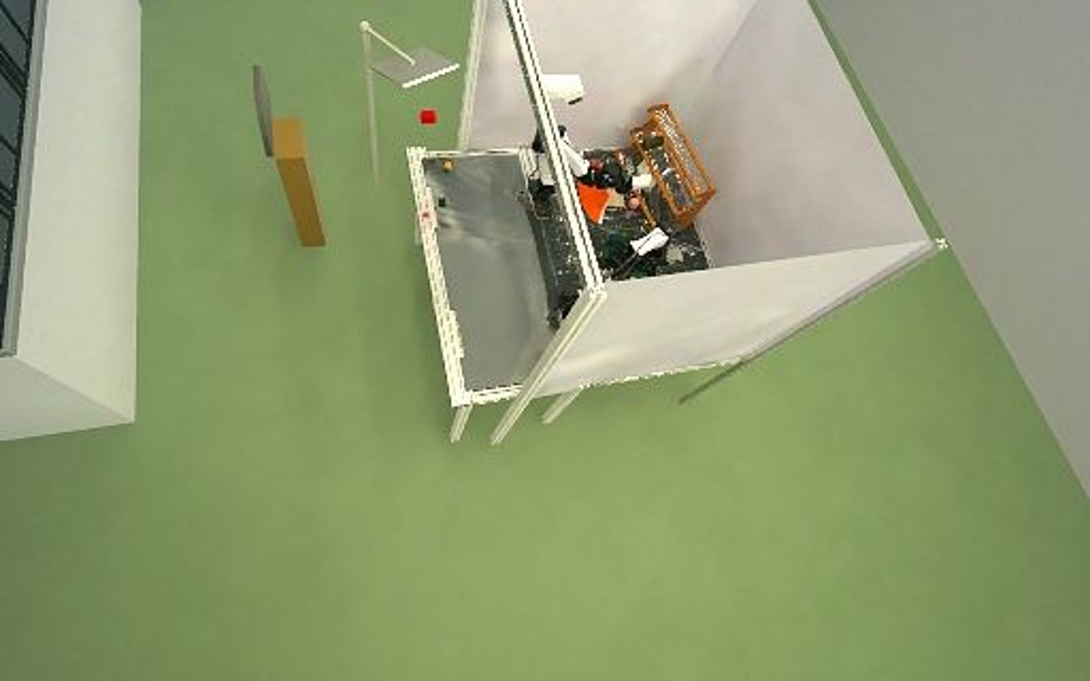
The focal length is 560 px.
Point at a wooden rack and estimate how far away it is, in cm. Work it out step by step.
Pixel: (675, 192)
Endpoints: (637, 127), (691, 222)
Span in pixels = √((691 − 637)² + (222 − 127)²) = 109 px
True span ≈ 52.8 cm
Depth = focal length × true span ÷ span in pixels = 560 × 52.8 ÷ 109 = 271.3 cm
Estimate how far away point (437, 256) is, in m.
2.383
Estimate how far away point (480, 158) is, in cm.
261.5
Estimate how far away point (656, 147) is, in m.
2.661
